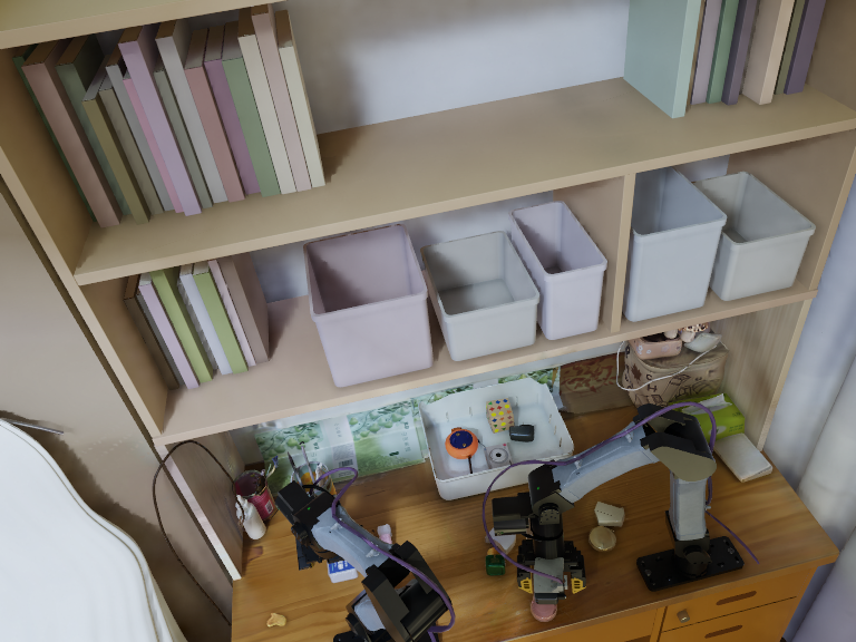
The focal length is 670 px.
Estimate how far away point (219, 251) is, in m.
0.938
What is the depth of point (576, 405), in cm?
170.4
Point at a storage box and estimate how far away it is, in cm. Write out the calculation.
Pixel: (472, 307)
Endpoints: (433, 305), (533, 283)
Apparent span = √((533 − 433)² + (305 − 283)²) = 102 px
Actual span ≈ 19.1 cm
Depth = focal length × actual span ÷ apparent span = 670 × 19.1 ÷ 102 = 125.5 cm
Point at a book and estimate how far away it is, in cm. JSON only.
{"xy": [229, 337], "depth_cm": 117.4}
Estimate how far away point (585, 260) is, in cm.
120.5
